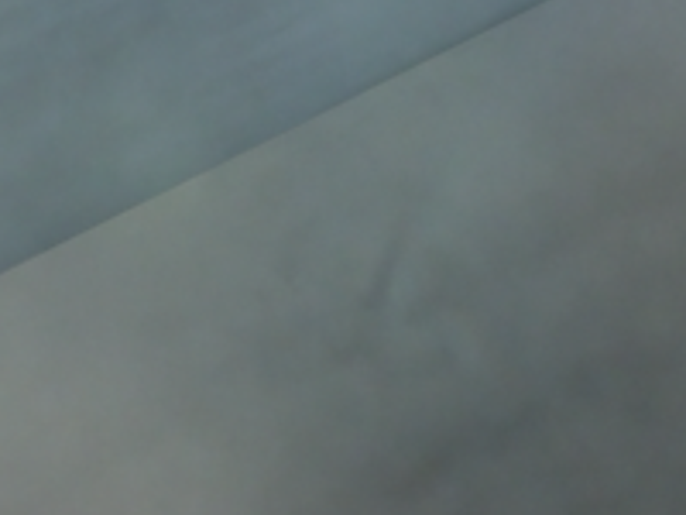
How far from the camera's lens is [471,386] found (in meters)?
0.45

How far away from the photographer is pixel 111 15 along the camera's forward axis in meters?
0.39

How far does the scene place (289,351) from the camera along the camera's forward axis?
453 millimetres

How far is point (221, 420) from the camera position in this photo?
441 mm

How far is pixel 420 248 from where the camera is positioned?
0.47m

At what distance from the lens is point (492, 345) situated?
0.46 metres

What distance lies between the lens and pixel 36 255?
0.46m

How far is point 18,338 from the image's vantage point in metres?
0.45

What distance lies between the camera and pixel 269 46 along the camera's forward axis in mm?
443
